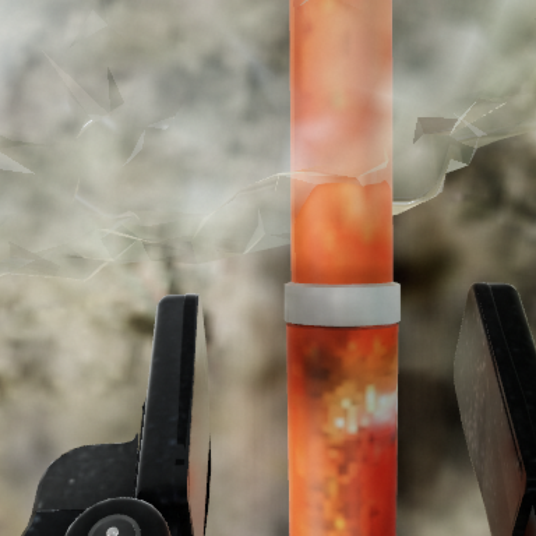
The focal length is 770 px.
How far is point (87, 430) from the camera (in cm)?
14.1
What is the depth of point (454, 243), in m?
0.140
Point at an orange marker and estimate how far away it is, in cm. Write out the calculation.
Position in the image: (321, 278)
Opposite edges: (342, 183), (342, 328)
Size in the image = 328 − 183 = 145 px
True size ≈ 2.3 cm
Depth = focal length × true size ÷ size in the image = 770 × 2.3 ÷ 145 = 12.2 cm
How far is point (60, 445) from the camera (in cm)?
14.1
